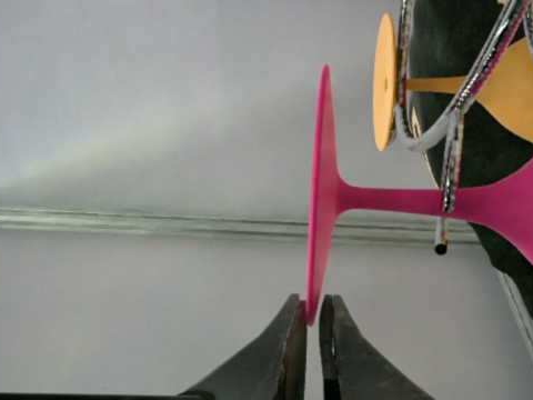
jaw tip to the silver wine glass rack at (446, 125) distance: 0.076 m.
